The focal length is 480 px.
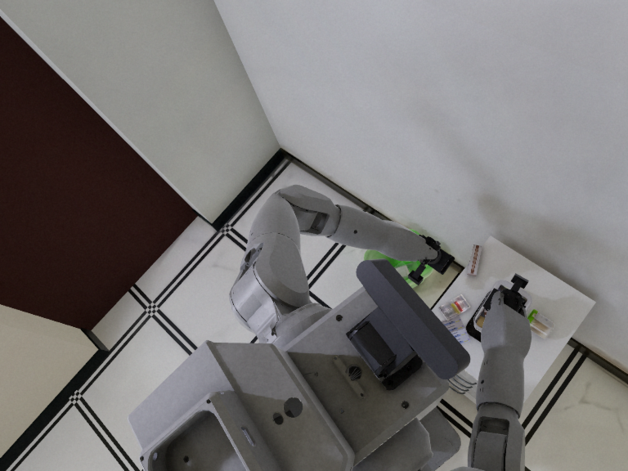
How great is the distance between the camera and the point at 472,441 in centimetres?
103.6

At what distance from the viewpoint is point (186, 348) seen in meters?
2.482

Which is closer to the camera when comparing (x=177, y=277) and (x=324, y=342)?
(x=324, y=342)

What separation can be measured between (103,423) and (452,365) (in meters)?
2.382

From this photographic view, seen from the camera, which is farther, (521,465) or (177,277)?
(177,277)

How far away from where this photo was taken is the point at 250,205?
273.1 centimetres

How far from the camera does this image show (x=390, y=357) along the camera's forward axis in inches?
23.14

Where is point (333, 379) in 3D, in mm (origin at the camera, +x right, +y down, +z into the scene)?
(27, 200, 661)

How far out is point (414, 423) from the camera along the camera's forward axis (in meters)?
0.700

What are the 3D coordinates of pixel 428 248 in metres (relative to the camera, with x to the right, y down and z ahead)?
(0.325, 0.038, 1.360)

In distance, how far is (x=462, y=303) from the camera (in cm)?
165.7

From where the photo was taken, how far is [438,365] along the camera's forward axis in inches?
21.77

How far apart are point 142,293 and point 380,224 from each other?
179.9cm

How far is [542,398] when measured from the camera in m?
2.074

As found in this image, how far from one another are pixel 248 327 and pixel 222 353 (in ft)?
0.646

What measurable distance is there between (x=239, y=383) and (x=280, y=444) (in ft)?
0.297

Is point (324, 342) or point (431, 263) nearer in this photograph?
point (324, 342)

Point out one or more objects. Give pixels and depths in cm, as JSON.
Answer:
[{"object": "clear flat packet", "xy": [452, 308], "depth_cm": 165.7}, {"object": "green lidded swab tub", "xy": [540, 323], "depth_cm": 152.8}]
